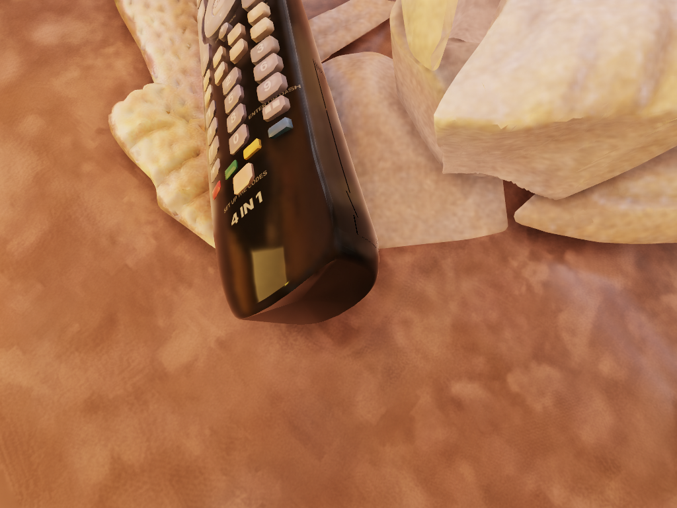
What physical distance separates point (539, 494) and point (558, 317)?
57 mm

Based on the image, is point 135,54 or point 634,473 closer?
point 634,473

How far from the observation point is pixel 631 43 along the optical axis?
0.074 m

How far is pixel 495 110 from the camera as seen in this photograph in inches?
3.26

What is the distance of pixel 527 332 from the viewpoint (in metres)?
0.131

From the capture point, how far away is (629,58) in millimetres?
75

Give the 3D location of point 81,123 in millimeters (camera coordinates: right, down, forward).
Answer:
(-115, -58, 166)

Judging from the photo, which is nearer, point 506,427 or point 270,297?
point 270,297

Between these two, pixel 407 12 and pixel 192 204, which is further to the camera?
pixel 192 204

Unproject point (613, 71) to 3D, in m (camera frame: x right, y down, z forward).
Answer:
(0.056, -0.037, 0.076)

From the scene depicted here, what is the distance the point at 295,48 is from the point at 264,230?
5.6cm

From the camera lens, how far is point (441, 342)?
0.427ft

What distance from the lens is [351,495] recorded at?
0.375 ft

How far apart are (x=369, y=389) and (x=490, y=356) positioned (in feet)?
0.142

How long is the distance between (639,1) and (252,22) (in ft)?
0.321

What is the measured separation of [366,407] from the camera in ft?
0.404

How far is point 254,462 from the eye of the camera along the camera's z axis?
11.8cm

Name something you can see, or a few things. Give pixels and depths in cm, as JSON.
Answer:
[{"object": "black remote control", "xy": [259, 227], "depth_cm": 8.7}]
